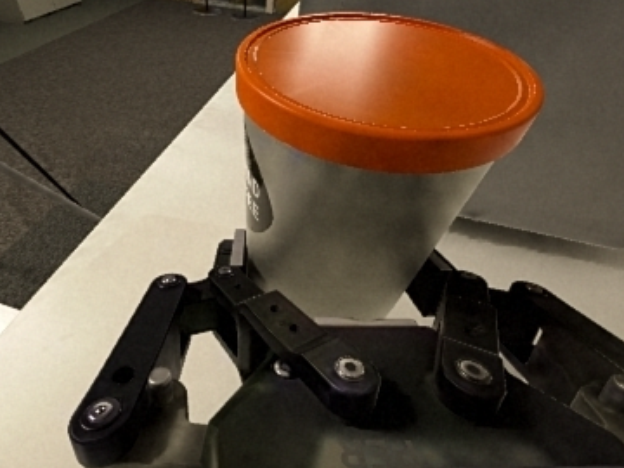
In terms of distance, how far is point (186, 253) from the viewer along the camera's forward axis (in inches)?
10.21

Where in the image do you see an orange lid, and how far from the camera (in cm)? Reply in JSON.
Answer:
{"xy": [305, 63], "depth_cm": 8.4}

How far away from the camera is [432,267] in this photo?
0.441 feet

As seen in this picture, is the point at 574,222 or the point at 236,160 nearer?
the point at 574,222

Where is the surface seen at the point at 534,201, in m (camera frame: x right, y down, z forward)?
(0.166, -0.026, 0.295)

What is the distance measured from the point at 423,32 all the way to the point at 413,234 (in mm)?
66

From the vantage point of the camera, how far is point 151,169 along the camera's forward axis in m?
0.325

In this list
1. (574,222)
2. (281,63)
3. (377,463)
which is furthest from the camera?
(574,222)

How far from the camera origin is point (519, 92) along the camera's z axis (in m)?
0.085

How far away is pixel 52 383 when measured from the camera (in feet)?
0.573

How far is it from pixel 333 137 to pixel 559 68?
0.736ft

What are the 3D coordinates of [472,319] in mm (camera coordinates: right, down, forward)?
(39, 23, 95)

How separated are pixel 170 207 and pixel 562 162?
31.4 cm

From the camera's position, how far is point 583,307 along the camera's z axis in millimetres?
297

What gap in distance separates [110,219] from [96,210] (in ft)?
4.718

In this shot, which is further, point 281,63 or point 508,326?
point 508,326

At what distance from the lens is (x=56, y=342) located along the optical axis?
19.1 centimetres

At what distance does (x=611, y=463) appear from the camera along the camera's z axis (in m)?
0.070
